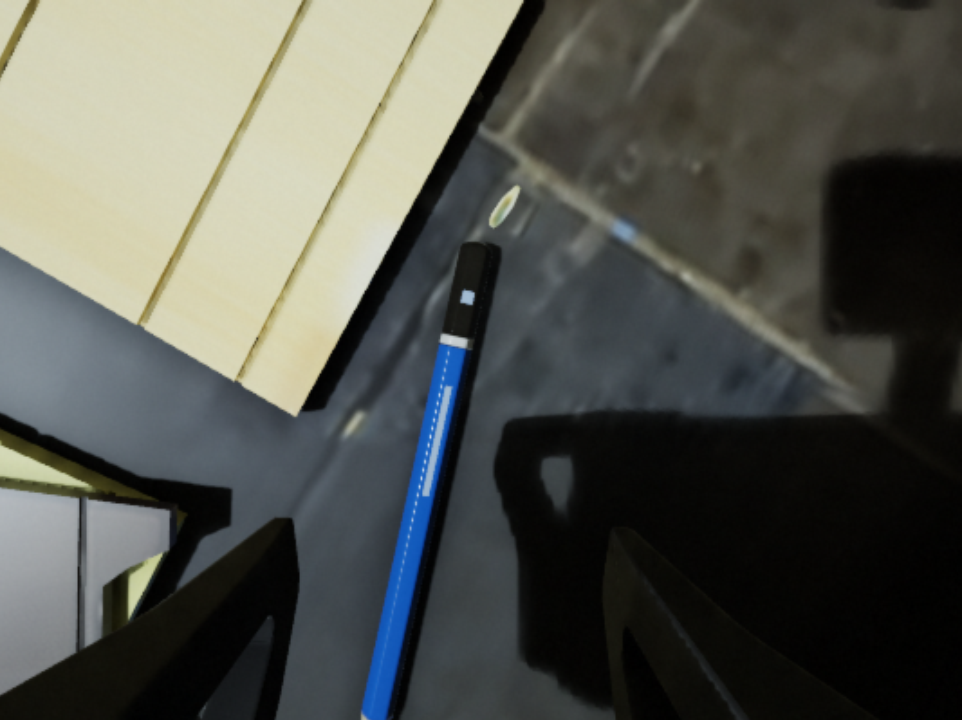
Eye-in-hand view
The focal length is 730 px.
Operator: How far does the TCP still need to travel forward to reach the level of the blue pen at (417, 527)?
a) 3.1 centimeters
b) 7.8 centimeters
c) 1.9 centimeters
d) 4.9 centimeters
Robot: d)
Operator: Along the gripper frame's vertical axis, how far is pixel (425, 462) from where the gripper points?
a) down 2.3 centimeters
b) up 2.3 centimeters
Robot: a)
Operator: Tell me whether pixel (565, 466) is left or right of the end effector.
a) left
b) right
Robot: b)
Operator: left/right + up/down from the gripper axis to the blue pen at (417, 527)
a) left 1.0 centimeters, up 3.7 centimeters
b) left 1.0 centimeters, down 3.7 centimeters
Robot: b)
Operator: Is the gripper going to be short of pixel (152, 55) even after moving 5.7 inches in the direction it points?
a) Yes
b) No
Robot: b)
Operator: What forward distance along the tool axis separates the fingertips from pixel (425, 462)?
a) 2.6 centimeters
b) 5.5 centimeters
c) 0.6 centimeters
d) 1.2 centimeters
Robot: b)
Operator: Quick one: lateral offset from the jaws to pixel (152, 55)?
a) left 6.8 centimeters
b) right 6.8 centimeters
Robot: a)
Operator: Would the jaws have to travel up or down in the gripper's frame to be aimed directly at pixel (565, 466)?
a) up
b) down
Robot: b)
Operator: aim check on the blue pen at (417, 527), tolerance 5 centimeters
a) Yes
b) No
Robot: a)
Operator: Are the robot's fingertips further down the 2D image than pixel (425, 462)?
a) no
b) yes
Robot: b)
